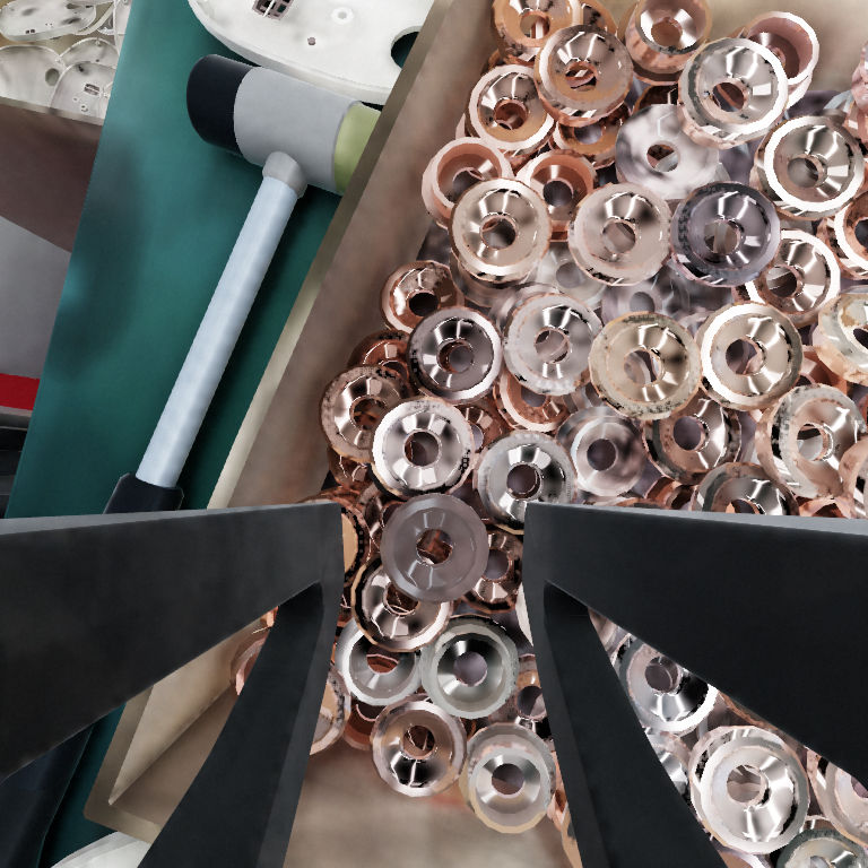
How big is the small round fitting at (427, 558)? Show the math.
Physical size ≈ 2.1 cm
Edges: (405, 594), (464, 502)
Size in pixels = √((464 - 405)² + (594 - 502)²) = 109 px
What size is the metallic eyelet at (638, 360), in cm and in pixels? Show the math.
Physical size ≈ 2.1 cm
Edges: (601, 332), (690, 400)
Size in pixels = √((690 - 601)² + (400 - 332)²) = 112 px
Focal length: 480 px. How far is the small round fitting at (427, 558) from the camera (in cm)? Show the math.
Distance = focal length · physical size / size in pixels = 480 · 2.1 / 109 = 9.2 cm
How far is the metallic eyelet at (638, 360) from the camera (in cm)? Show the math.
Distance = focal length · physical size / size in pixels = 480 · 2.1 / 112 = 9.0 cm
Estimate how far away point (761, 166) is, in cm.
9.4
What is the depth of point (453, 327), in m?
0.101
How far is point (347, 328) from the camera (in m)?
0.108
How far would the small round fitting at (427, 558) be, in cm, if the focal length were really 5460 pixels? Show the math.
Distance = focal length · physical size / size in pixels = 5460 · 2.1 / 109 = 105.2 cm
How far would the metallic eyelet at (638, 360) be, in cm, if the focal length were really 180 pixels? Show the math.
Distance = focal length · physical size / size in pixels = 180 · 2.1 / 112 = 3.4 cm
